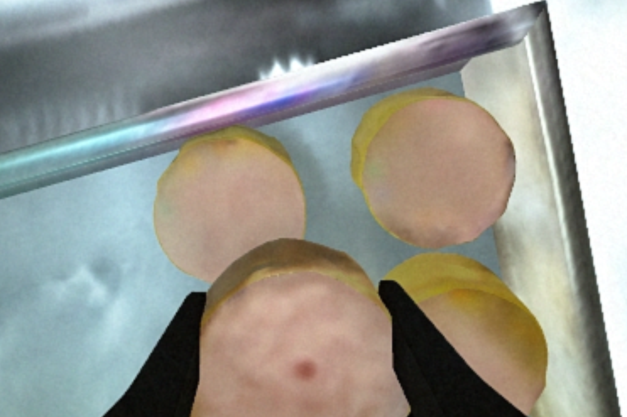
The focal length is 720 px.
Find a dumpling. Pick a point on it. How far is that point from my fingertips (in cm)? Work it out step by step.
Where the fingertips would meet: at (291, 309), depth: about 13.5 cm
Dumpling: at (411, 174), depth: about 16.5 cm
Ahead = object depth - fingertip depth = 16.5 - 13.5 = 3.0 cm
Right of the fingertips: about 2.9 cm
Down from the fingertips: about -2.3 cm
Straight-line distance = sqrt(ahead^2 + right^2 + down^2) = sqrt(3.0^2 + 2.9^2 + (-2.3)^2) = 4.8 cm
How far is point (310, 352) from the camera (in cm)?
11.7
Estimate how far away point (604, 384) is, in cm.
17.4
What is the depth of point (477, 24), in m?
0.16
